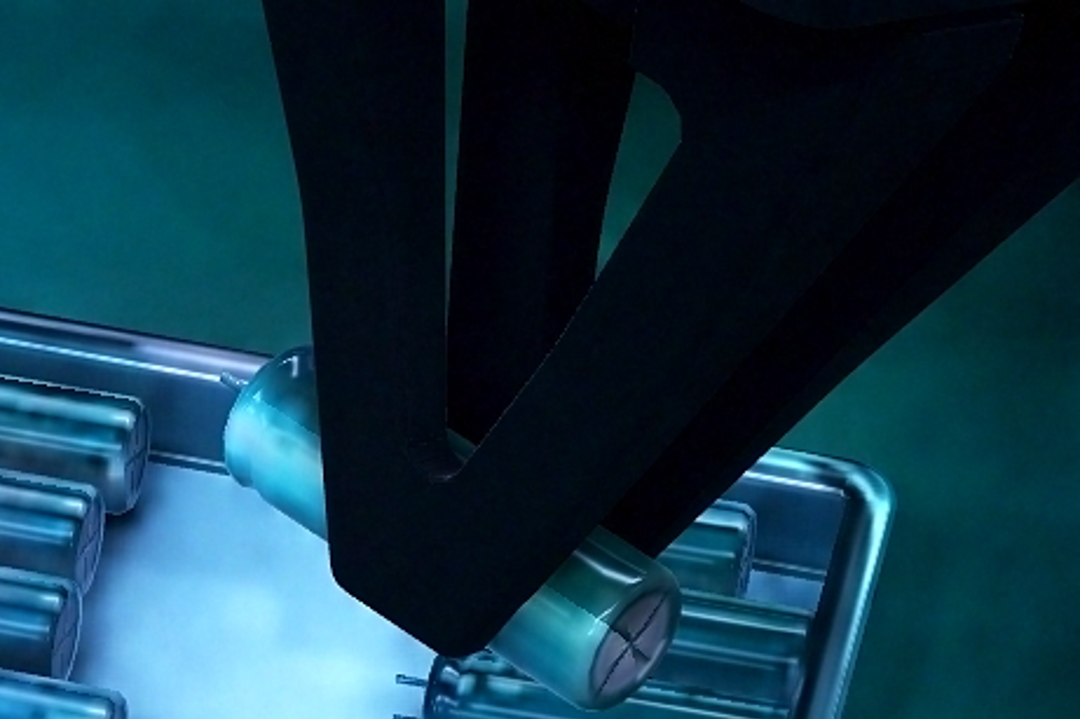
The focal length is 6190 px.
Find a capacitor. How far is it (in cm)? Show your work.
Location: (633, 619)
Edges: (549, 690), (641, 552)
Apparent span = √((641 - 549)² + (690 - 552)²) = 166 px
Actual span ≈ 1.4 cm
Distance from the camera = focal length · actual span / apparent span = 6190 · 1.4 / 166 = 52.2 cm
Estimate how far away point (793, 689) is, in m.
0.67
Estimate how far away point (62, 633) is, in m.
0.69
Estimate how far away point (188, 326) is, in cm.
73.3
